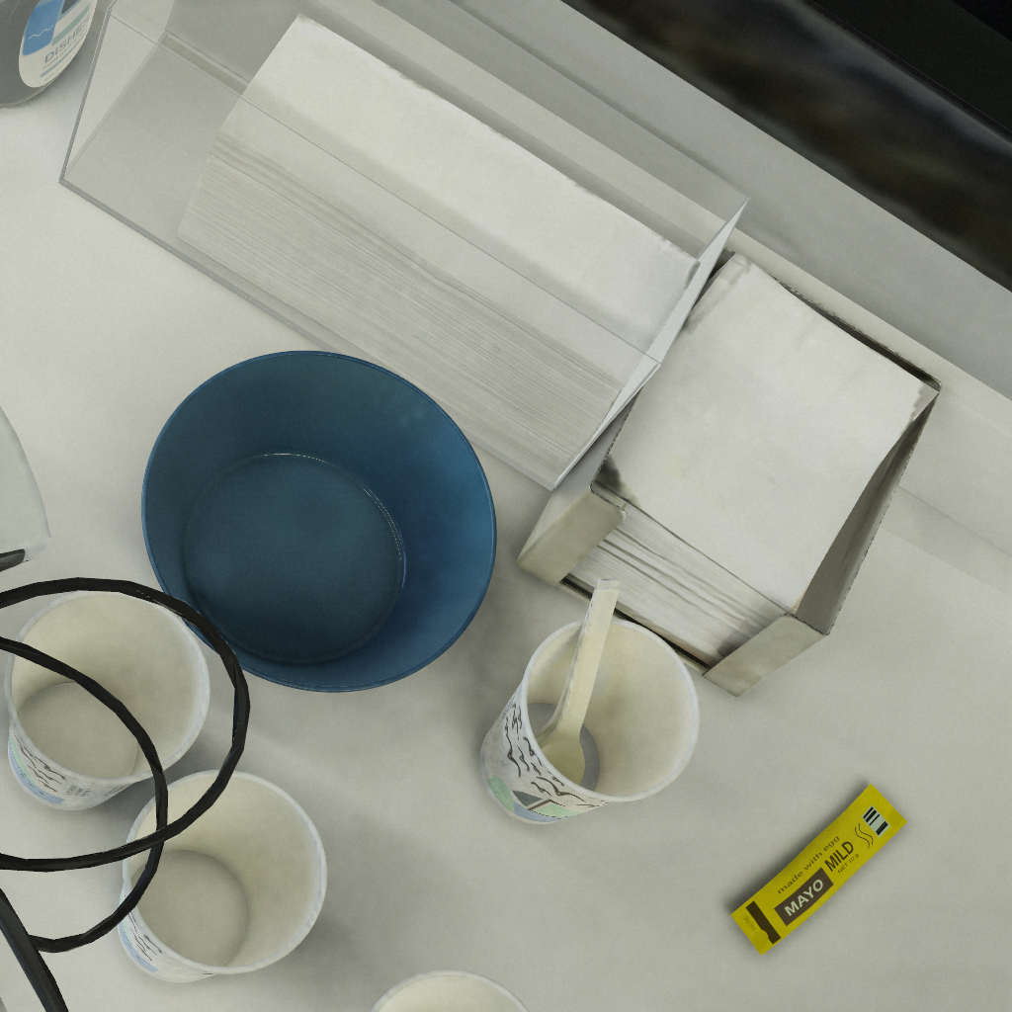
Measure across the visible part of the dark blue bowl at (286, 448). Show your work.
Actual span: about 17.6 cm
Opposite edges: (192, 391), (450, 646)
Span in pixels = sqrt((450 - 192)^2 + (646 - 391)^2) = 363 px
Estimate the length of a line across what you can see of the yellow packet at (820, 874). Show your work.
Actual span: about 2.8 cm
Opposite edges: (800, 852), (837, 891)
Span in pixels = sqrt((837 - 800)^2 + (891 - 852)^2) = 54 px
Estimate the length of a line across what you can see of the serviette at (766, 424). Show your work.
Actual span: about 13.8 cm
Opposite edges: (687, 546), (833, 323)
Span in pixels = sqrt((833 - 687)^2 + (546 - 323)^2) = 267 px
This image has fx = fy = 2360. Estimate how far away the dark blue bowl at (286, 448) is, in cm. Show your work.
Distance from the camera = focal length * actual span / span in pixels = 2360 * 17.6 / 363 = 114.4 cm
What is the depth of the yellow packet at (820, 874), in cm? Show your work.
Distance from the camera = focal length * actual span / span in pixels = 2360 * 2.8 / 54 = 122.4 cm
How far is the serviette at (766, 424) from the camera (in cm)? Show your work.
Distance from the camera = focal length * actual span / span in pixels = 2360 * 13.8 / 267 = 122.0 cm
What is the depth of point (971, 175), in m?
0.595
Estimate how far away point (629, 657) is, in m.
1.140
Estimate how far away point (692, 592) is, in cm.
119.9
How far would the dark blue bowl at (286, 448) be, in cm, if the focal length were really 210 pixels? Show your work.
Distance from the camera = focal length * actual span / span in pixels = 210 * 17.6 / 363 = 10.2 cm
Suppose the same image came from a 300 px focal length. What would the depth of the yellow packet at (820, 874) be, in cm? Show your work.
Distance from the camera = focal length * actual span / span in pixels = 300 * 2.8 / 54 = 15.6 cm
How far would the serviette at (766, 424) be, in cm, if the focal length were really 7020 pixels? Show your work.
Distance from the camera = focal length * actual span / span in pixels = 7020 * 13.8 / 267 = 362.8 cm
